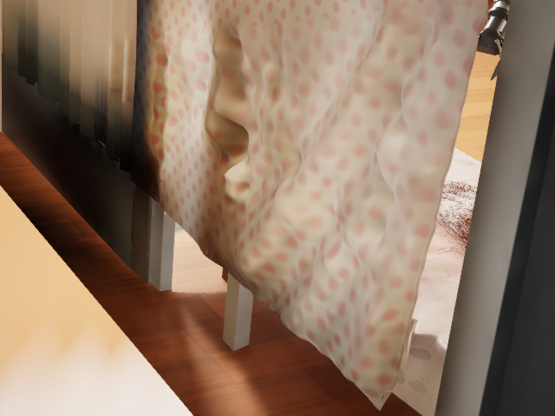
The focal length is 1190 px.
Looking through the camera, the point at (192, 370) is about 2.50 m away.
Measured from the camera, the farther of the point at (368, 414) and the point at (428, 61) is the point at (368, 414).
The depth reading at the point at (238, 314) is 2.55 m.
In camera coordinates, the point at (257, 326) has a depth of 2.70 m.
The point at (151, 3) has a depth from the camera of 2.56 m.
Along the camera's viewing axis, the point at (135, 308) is 2.72 m out.
